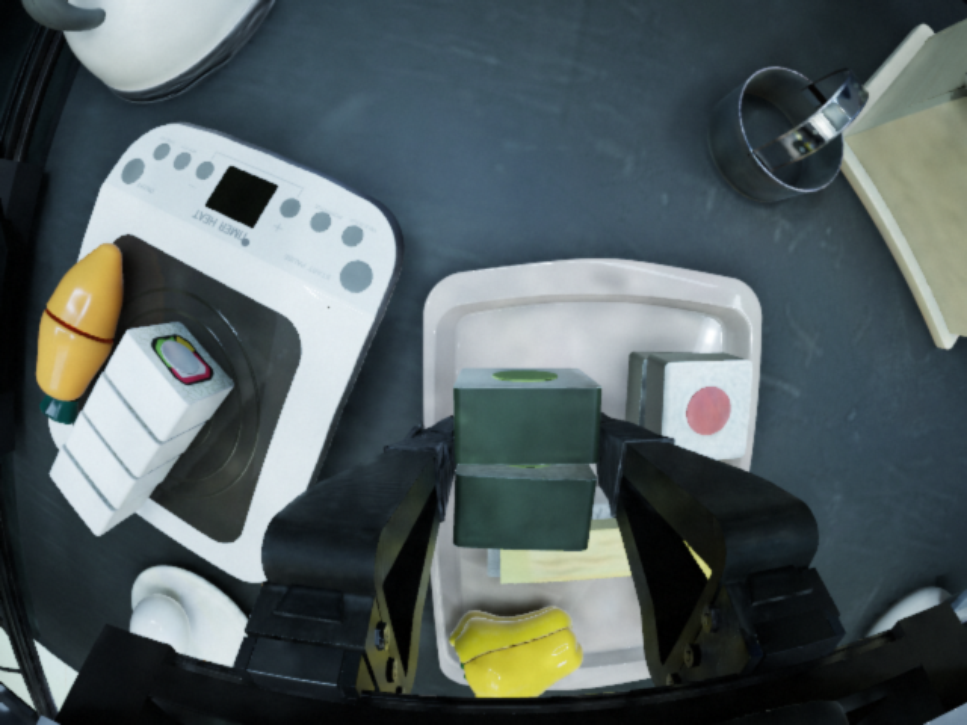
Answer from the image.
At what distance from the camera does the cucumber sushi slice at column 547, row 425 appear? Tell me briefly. It's roughly 4.7 inches from the lens.
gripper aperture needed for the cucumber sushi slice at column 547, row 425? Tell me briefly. I'd estimate 1.4 inches.
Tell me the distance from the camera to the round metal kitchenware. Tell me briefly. It's roughly 6.4 inches from the lens.
